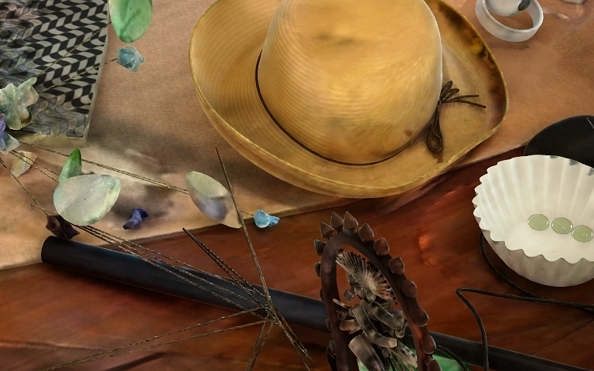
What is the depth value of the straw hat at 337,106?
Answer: Around 1.098 m
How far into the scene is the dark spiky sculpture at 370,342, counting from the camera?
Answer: Around 0.835 m
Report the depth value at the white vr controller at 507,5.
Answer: Around 1.311 m
